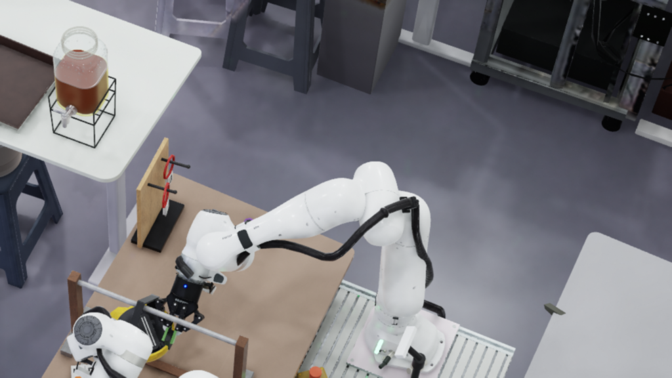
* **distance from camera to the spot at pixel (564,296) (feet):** 15
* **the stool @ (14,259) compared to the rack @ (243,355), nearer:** rack
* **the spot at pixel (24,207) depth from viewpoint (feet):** 18
